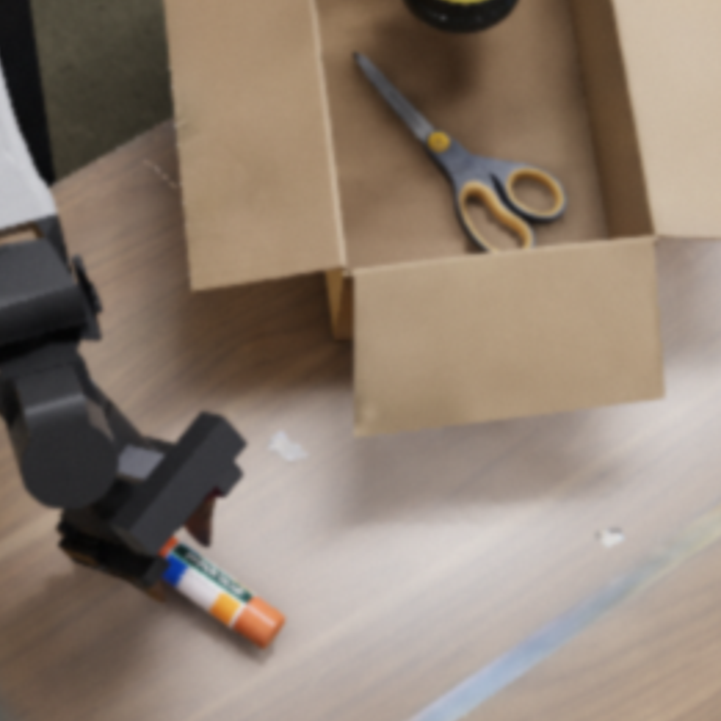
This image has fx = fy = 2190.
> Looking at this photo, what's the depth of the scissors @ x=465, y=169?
~5.2 feet
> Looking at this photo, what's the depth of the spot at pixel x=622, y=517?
~5.0 feet
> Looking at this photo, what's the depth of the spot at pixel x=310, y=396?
~5.1 feet
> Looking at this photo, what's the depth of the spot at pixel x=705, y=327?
~5.2 feet
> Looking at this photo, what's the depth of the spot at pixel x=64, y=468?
~4.1 feet
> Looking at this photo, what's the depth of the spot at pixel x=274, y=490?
~5.0 feet
